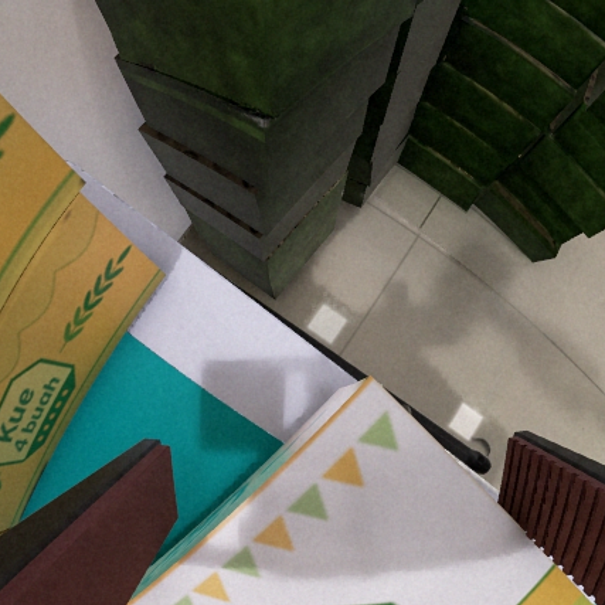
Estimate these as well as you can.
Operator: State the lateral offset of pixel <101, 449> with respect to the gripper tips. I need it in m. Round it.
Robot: 0.10 meters to the left
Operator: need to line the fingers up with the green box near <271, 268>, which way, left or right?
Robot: Left
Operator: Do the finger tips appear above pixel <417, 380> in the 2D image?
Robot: No
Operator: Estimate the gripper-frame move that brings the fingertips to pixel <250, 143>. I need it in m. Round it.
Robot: 0.04 meters to the left, then 0.13 meters up, then 0.08 meters forward
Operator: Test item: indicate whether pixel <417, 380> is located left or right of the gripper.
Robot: Right
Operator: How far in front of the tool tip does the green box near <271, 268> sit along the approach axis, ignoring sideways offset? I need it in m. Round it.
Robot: 0.29 meters
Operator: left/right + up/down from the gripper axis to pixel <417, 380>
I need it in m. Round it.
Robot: 0.15 meters to the right, then 0.04 meters down
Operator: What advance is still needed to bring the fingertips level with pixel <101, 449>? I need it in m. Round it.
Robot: 0.04 meters
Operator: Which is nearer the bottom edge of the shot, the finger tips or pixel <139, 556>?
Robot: Pixel <139, 556>
